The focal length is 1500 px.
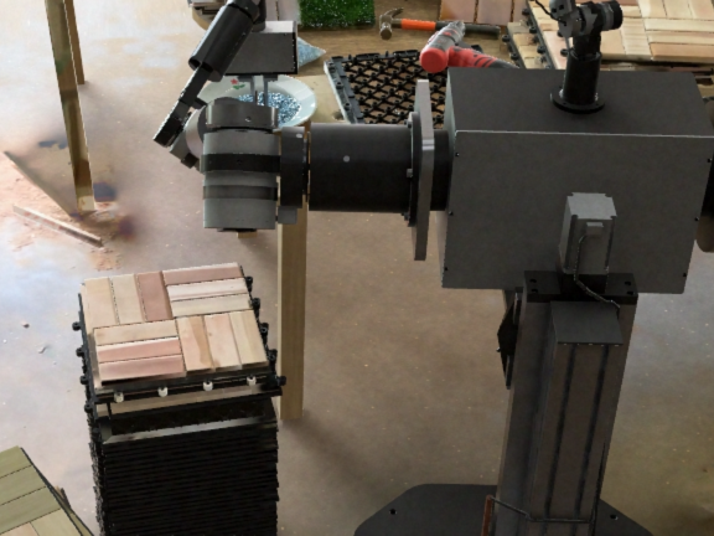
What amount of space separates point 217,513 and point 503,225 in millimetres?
940

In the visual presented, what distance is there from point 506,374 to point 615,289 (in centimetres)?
20.9

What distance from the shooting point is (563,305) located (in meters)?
1.888

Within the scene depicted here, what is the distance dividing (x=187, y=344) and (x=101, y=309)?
18.1cm

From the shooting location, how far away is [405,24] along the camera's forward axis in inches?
117.71

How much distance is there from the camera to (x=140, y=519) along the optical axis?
261.1 cm

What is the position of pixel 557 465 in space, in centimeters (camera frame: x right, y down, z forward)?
(26.0, 25.7, 195.9)

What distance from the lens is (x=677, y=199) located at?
1.955 m

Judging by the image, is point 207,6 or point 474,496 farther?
point 207,6

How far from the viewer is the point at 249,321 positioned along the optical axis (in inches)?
102.04

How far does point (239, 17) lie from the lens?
2.428 metres

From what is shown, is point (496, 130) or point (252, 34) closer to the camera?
point (496, 130)

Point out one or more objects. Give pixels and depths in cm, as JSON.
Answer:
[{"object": "tile", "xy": [236, 346], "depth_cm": 253.8}]

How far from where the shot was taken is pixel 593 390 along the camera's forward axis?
187.9cm

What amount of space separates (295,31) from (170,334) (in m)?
0.562

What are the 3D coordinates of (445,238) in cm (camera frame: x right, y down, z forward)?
(11.8, -3.9, 199.6)

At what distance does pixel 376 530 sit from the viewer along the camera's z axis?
8.386 feet

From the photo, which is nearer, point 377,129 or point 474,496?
point 377,129
